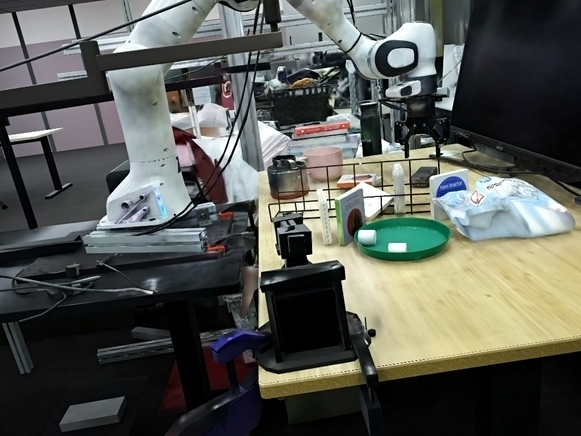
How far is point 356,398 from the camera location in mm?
1503

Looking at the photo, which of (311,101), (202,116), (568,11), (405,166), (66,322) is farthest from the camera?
(311,101)

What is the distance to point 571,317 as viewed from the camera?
0.605 m

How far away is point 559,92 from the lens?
1.005 metres

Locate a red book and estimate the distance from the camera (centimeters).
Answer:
[332, 126], 187.1 centimeters

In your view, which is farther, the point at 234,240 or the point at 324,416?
the point at 324,416

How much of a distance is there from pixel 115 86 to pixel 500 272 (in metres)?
0.808

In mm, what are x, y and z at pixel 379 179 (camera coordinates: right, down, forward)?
(259, -114, 1337)

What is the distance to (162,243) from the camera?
3.427 ft

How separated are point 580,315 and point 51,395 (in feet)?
6.213

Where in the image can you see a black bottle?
(373, 120)

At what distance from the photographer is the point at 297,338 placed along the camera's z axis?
589 mm

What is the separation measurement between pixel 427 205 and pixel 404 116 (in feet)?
6.122

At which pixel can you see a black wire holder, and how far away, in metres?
(419, 212), 1.056 metres

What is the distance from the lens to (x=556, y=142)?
39.53 inches

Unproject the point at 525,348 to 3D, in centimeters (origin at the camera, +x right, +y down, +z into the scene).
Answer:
(29.0, 16.1, 56.5)

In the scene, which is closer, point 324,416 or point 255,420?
point 255,420

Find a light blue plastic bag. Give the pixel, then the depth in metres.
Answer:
(496,218), 0.861 metres

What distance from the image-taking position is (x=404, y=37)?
3.719 feet

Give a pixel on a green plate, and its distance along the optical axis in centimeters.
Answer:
[429,243], 87.9 centimeters

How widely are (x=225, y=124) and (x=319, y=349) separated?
1634 mm

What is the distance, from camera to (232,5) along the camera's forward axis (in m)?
1.079
